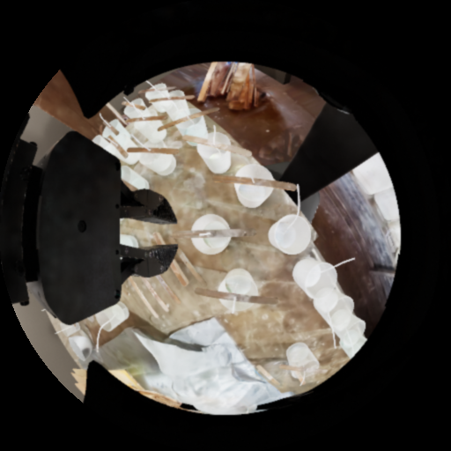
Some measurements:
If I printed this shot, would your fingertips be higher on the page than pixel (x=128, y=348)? yes
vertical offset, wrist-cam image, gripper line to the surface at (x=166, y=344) 0.206 metres down
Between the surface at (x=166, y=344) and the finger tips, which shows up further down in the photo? the surface at (x=166, y=344)
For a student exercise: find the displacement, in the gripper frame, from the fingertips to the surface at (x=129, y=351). 0.184 metres to the left, 0.311 metres down, 0.074 metres forward
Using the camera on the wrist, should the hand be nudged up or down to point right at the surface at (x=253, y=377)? down
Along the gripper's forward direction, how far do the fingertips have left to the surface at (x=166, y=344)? about 0.034 metres
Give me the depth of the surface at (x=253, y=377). about 0.241 metres
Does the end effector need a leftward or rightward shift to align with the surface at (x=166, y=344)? left
